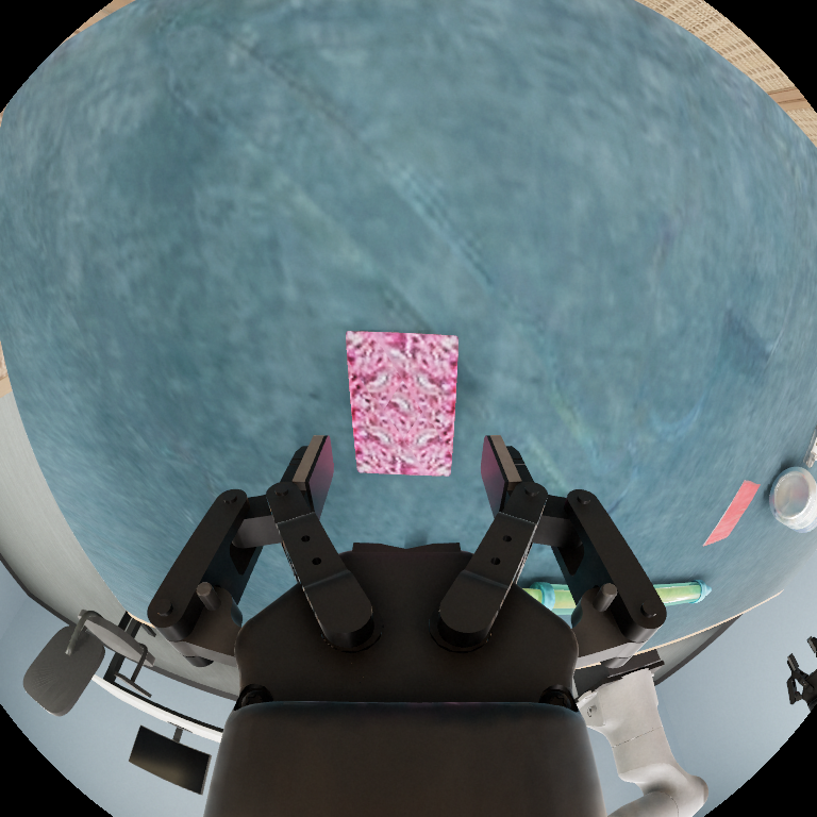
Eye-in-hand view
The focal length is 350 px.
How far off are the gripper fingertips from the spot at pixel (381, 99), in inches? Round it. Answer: 7 in.
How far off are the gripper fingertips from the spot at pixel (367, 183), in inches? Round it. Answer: 5 in.
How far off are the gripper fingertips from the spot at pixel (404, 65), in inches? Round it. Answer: 8 in.
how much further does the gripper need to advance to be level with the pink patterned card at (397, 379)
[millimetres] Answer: 36 mm.
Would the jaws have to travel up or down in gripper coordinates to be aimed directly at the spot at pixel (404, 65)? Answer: Up.
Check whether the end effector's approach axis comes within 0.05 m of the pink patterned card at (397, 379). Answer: Yep.
